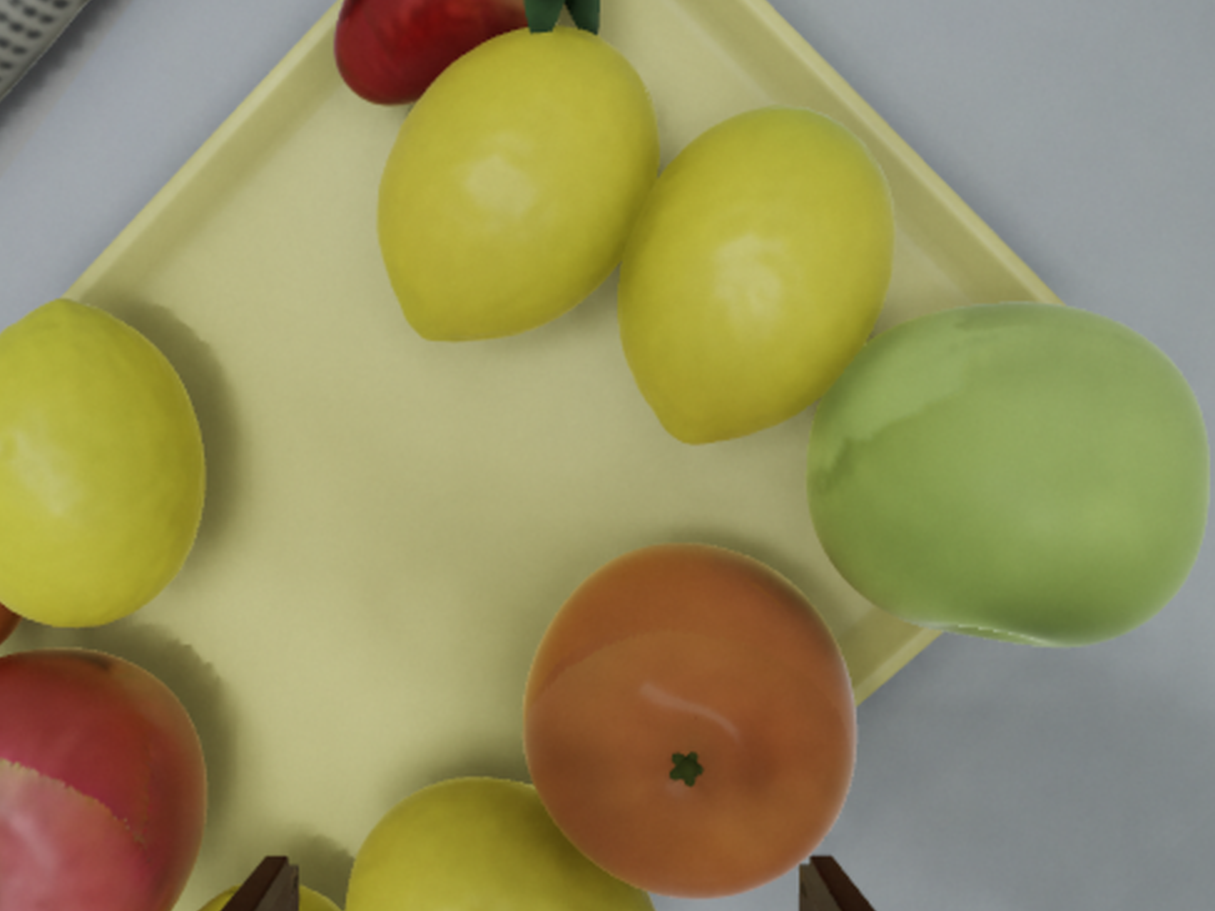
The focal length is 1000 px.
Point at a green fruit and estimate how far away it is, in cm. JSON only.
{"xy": [1034, 531], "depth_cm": 17.8}
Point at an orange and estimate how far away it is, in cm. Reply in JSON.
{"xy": [641, 747], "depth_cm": 20.3}
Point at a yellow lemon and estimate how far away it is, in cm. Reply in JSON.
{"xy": [800, 202], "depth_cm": 20.0}
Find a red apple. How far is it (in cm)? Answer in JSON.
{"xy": [56, 800], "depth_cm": 21.9}
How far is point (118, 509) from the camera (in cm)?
22.6
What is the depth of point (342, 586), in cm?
27.4
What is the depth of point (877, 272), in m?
0.208
